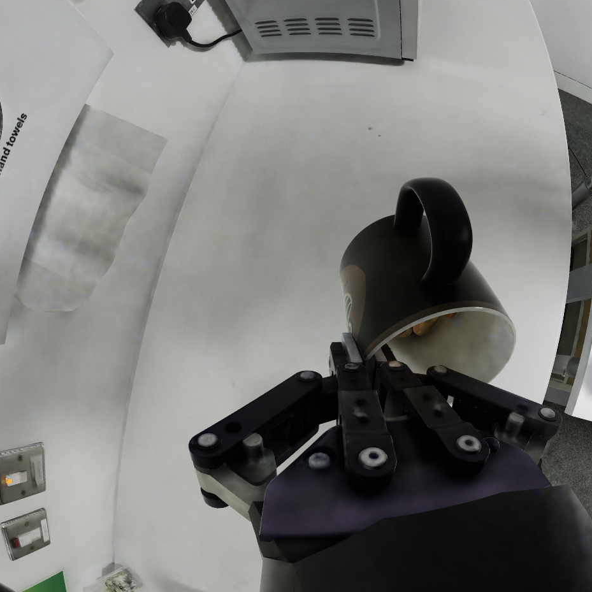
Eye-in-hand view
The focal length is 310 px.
If I'm looking through this camera, how far away is the glass @ x=119, y=580? In centimetres, please. Reply in plain English. The camera is separated from the glass @ x=119, y=580 by 35.5 cm.
If I'm looking through this camera, how far away is the black plug @ x=173, y=16? In centimetres, please. Reply in plain English. The camera is separated from the black plug @ x=173, y=16 by 26.6 cm.
If I'm looking through this camera, how far away is the black mug @ x=407, y=278? In centimetres, please. Reply in plain English. The camera is separated from the black mug @ x=407, y=278 by 13.8 cm.
If I'm looking through this camera, how far away is point x=338, y=17? In centimetres, please. Reply in plain English. The camera is separated from point x=338, y=17 by 32.2 cm.
If I'm looking through this camera, how far away is point x=579, y=133? In centimetres, please. Reply in plain English. The camera is separated from point x=579, y=133 by 102.9 cm.
If I'm looking through this camera, how far away is point x=489, y=405? In centimetres, please. Reply in plain English. The camera is separated from point x=489, y=405 by 9.1 cm.
What is the depth value of point x=175, y=178? In centimetres, please. Reply in plain English. The distance from the camera to point x=175, y=178 comes out to 42.7 cm.
Is the distance from the camera to point x=442, y=488 greater than the distance to point x=530, y=67? no
